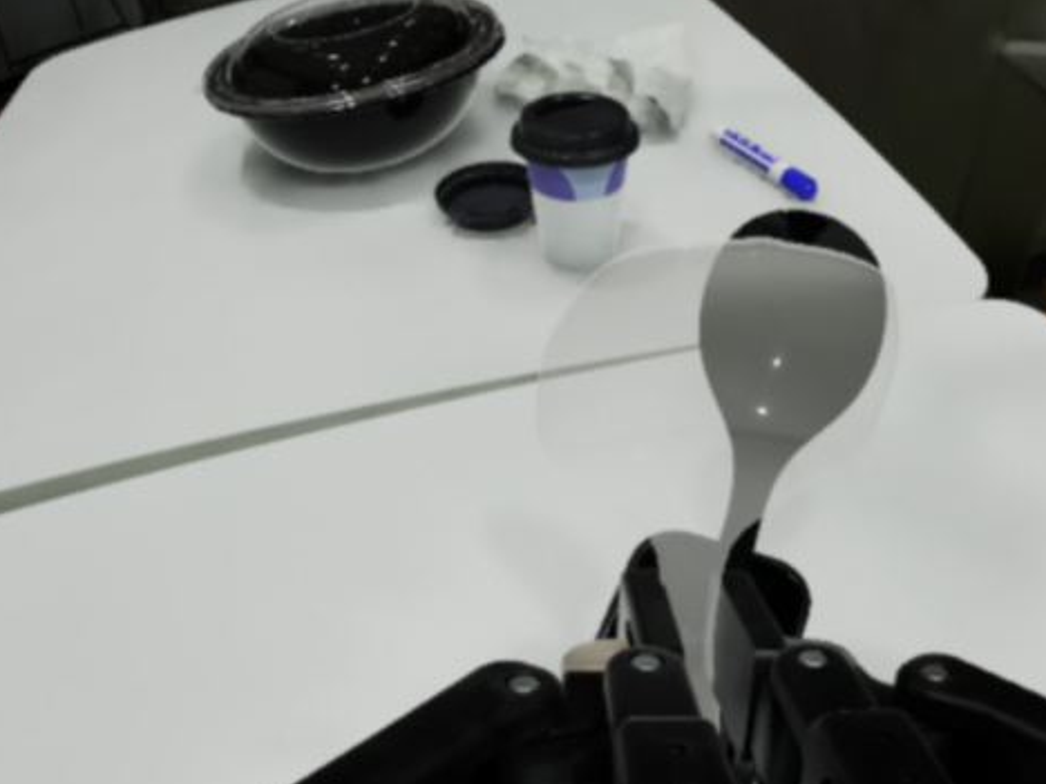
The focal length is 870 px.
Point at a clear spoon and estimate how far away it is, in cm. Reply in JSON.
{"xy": [731, 425], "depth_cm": 15.2}
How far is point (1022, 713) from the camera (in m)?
0.109
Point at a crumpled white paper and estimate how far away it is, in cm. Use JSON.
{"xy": [562, 68], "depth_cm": 69.3}
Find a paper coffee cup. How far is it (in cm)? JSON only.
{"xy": [588, 242], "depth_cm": 55.0}
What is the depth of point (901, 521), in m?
0.434
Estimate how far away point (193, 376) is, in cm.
52.8
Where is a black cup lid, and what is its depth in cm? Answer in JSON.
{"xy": [488, 206], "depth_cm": 62.7}
